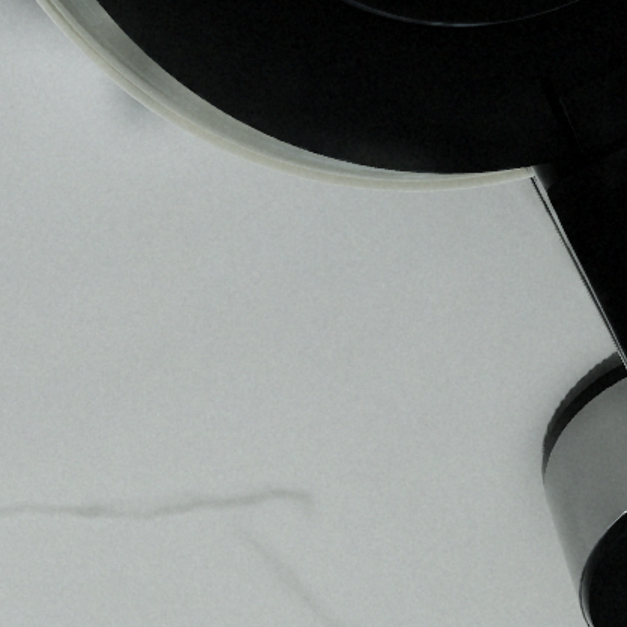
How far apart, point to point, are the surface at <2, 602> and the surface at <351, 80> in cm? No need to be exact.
I get 24 cm.

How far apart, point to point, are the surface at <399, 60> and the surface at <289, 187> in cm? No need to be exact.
I get 11 cm.

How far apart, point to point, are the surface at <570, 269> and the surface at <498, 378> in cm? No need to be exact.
I get 3 cm.

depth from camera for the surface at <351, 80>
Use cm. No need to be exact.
Roughly 11 cm from the viewpoint.

